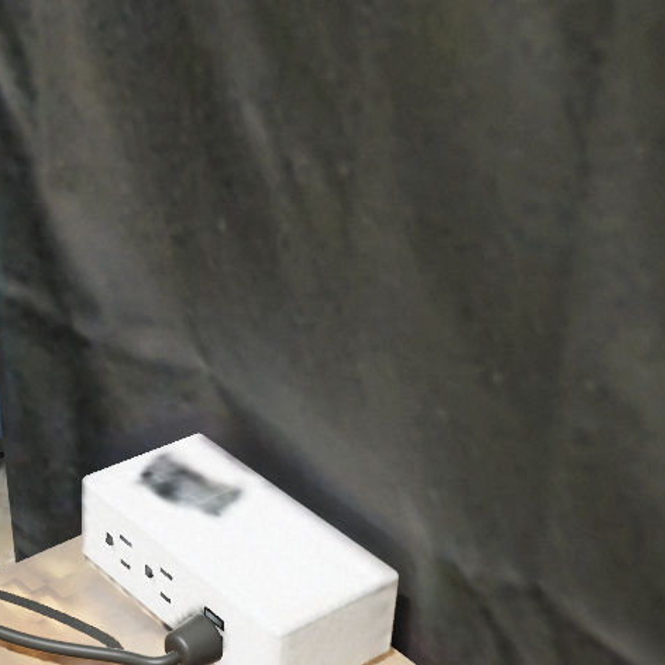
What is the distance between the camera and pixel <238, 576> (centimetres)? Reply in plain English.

Estimated at 67.7 centimetres.

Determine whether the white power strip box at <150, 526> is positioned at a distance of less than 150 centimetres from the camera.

Yes

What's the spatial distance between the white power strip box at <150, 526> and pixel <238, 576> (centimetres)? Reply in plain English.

My estimate is 5.2 centimetres.

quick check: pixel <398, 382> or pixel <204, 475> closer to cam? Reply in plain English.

The nearer one is pixel <398, 382>.

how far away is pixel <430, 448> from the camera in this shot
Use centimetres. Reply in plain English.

The camera is 64.5 centimetres from pixel <430, 448>.

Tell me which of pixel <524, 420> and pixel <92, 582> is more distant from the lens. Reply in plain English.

I'd go with pixel <92, 582>.

